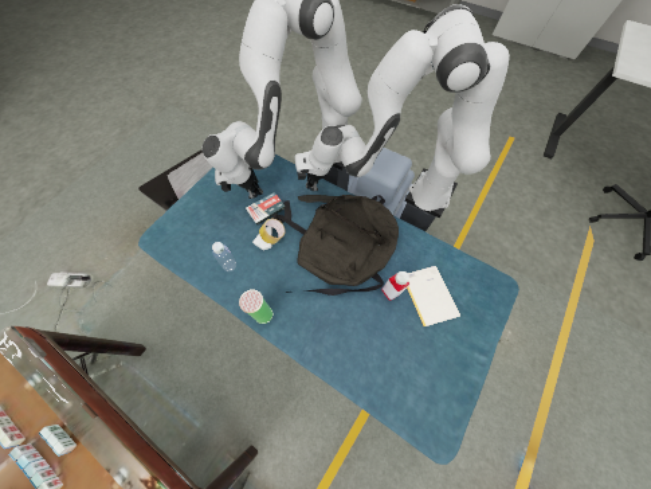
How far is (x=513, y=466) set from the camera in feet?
4.715

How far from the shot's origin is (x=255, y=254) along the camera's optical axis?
3.654 ft

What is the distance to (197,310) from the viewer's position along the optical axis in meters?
1.781

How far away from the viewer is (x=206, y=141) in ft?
2.703

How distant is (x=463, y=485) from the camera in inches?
55.21

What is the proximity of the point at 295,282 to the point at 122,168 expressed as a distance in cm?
217.4

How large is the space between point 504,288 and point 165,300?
1932 mm

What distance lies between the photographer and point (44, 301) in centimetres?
180.3

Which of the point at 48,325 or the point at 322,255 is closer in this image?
the point at 322,255

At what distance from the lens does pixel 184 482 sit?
0.859m

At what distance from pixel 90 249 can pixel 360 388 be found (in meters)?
2.165

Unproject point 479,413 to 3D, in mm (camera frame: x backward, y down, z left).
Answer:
(-1541, 958, -878)

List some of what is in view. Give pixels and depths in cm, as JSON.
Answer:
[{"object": "white booklet", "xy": [435, 289], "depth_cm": 104.9}]

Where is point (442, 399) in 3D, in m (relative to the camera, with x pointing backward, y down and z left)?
(-0.893, 0.511, -0.385)

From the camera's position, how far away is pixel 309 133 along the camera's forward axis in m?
2.481

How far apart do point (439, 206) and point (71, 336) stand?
1.728 metres

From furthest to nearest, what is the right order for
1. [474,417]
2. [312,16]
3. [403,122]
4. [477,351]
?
[403,122] > [474,417] > [477,351] > [312,16]

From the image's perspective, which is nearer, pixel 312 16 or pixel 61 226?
pixel 312 16
